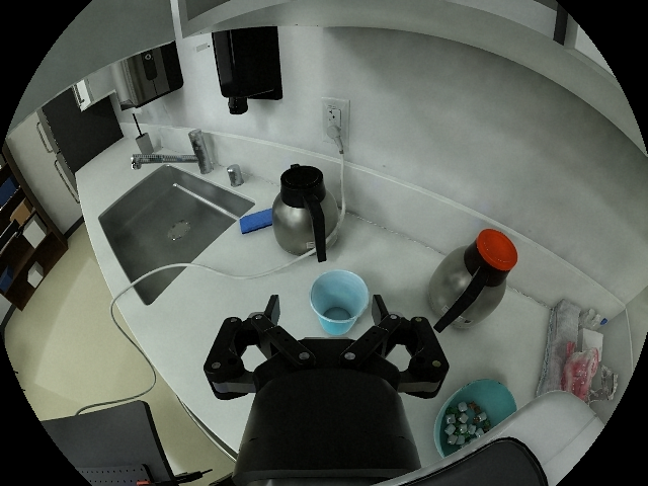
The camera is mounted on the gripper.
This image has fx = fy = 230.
For this image, determine the depth of the spot at pixel 525,155. Answer in inches. Answer in a sentence.
Answer: Seen from the camera, the spot at pixel 525,155 lies at a depth of 11.4 in.
Is the blue plastic cup at 336,315 nearer than 31 in to the camera or not?
Answer: Yes
I need to know: is the carafe at 469,295 over 4.7 in from the camera?
Answer: Yes
From the camera's point of view, is the spot at pixel 330,32 or the spot at pixel 135,172 farther away? Answer in a sentence.
Answer: Between the spot at pixel 135,172 and the spot at pixel 330,32, the greater distance from the camera belongs to the spot at pixel 135,172.
